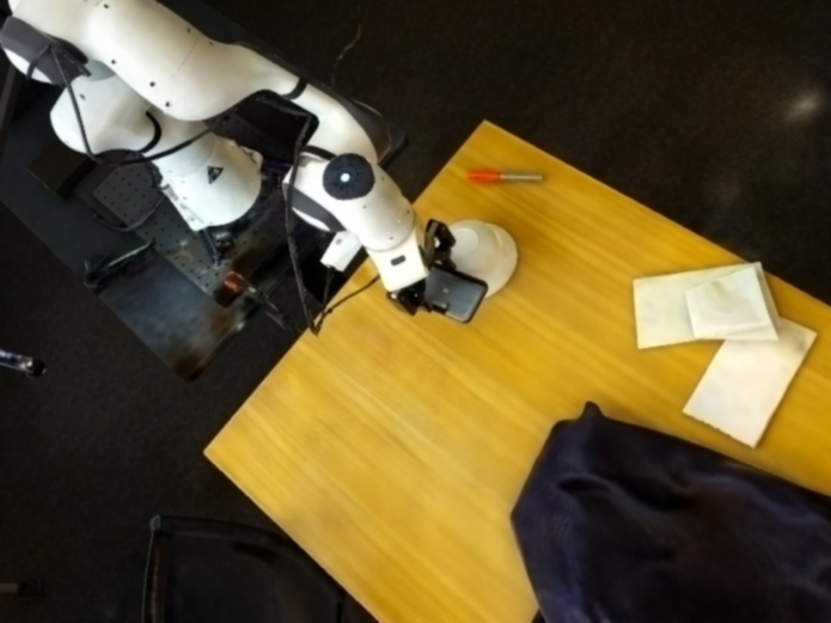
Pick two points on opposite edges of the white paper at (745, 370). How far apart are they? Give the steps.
Actual size ≈ 11.3 cm
Edges: (716, 354), (785, 392)
Apparent size = √((785 − 716)² + (392 − 354)²) = 79 px
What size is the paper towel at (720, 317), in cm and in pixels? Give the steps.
Actual size ≈ 10.9 cm
Edges: (693, 327), (765, 302)
Apparent size = √((765 − 693)² + (327 − 302)²) = 76 px
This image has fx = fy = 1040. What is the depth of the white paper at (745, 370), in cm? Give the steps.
Depth = focal length × actual size / apparent size = 1040 × 11.3 / 79 = 148.8 cm
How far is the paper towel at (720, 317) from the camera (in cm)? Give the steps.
Depth = focal length × actual size / apparent size = 1040 × 10.9 / 76 = 149.2 cm
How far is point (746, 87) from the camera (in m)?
2.60
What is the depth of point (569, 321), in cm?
163.5
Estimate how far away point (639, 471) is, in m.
1.44
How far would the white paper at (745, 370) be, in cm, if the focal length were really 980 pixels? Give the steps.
Depth = focal length × actual size / apparent size = 980 × 11.3 / 79 = 140.2 cm
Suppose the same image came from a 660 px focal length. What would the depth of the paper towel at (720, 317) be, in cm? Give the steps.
Depth = focal length × actual size / apparent size = 660 × 10.9 / 76 = 94.7 cm
